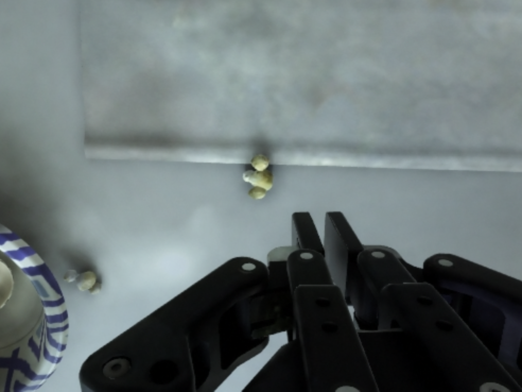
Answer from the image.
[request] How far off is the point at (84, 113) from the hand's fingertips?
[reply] Roughly 151 millimetres
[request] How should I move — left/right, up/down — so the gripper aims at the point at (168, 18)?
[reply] Left by 71 millimetres / up by 90 millimetres
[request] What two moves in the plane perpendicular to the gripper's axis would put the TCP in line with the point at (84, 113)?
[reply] Left by 122 millimetres / up by 39 millimetres
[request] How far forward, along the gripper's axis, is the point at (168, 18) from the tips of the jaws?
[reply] Roughly 78 millimetres
